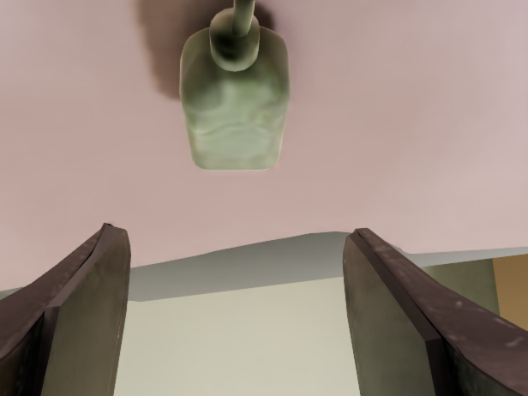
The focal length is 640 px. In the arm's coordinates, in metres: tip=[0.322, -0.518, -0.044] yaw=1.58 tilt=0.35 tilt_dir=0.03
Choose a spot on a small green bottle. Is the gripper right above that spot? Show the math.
Small green bottle: at (238, 123)
Spot straight below the gripper: (231, 112)
Error right in the picture ≈ 0.002 m
Error up in the picture ≈ -0.006 m
Picture right, in the arm's axes = (cos(yaw), sin(yaw)) = (cos(1.58), sin(1.58)) = (-0.009, 1.000)
Picture up, in the arm's axes = (-sin(yaw), cos(yaw)) = (-1.000, -0.009)
Move = error right × picture right + error up × picture up = 0.002 × (-0.009, 1.000) + (-0.006) × (-1.000, -0.009) = (0.006, 0.002) m
Target = tip + move = (0.322, -0.518) + (0.006, 0.002) = (0.328, -0.516) m
Distance to move = √(0.006² + 0.002²) = 0.006 m
Lined up (within 0.02 m)? 0.006 < 0.02, so yes
